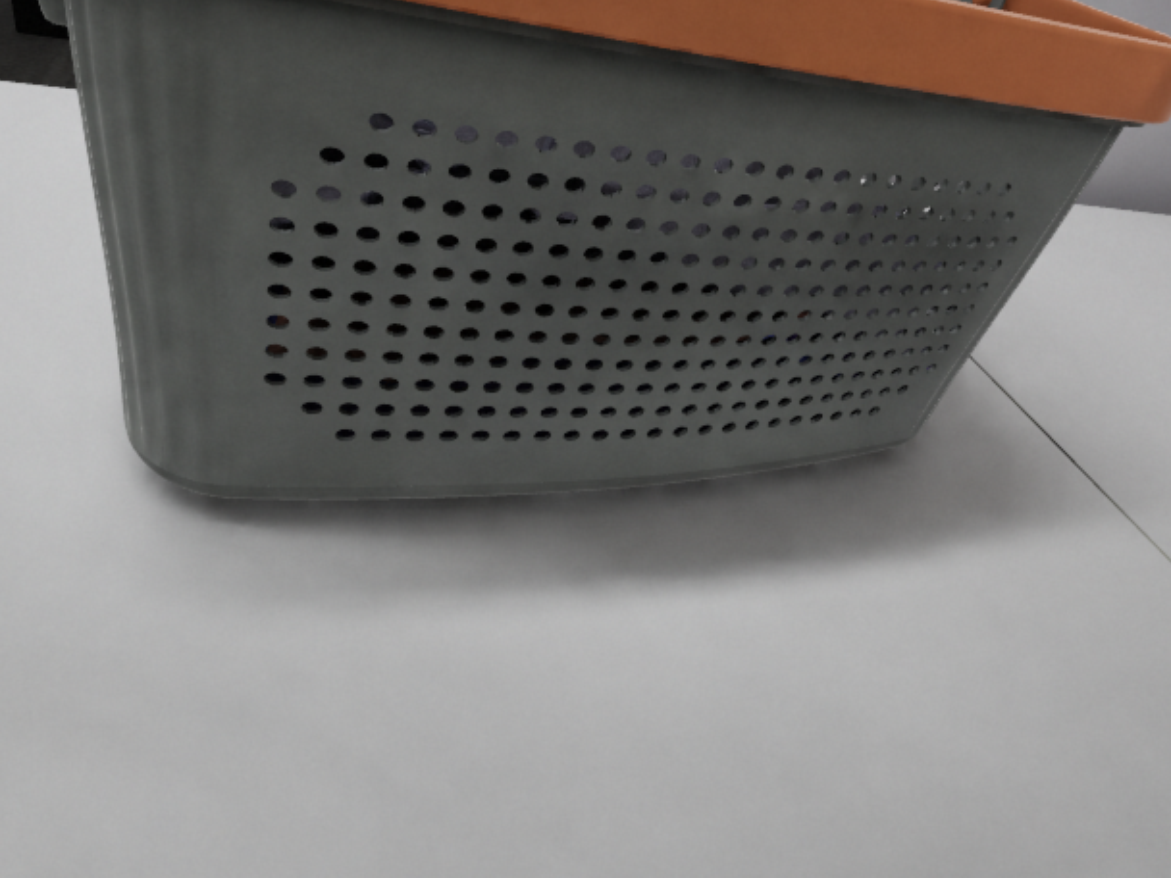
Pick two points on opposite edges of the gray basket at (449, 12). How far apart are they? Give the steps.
Actual size ~ 31.2 cm
Edges: (85, 134), (1118, 134)
Size in pixels = 1118 - 85 = 1033 px
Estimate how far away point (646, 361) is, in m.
0.26
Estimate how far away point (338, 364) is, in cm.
23.3
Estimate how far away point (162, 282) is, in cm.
21.2
